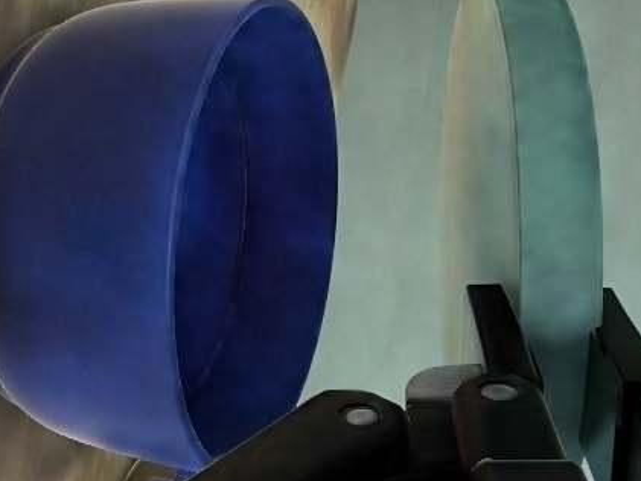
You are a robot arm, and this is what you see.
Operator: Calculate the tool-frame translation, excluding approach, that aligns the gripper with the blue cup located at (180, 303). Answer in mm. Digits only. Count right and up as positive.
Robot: -83, -32
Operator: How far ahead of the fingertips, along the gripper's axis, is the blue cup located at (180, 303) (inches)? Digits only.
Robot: 3.6
